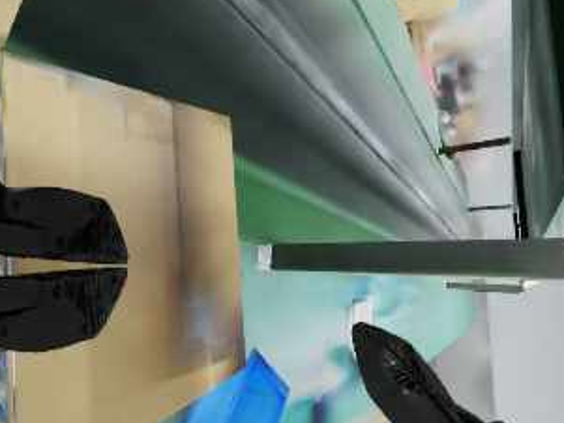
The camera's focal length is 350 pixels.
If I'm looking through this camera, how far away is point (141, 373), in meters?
0.23 meters

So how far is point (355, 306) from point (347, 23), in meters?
0.84 meters

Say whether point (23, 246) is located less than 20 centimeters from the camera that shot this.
Yes

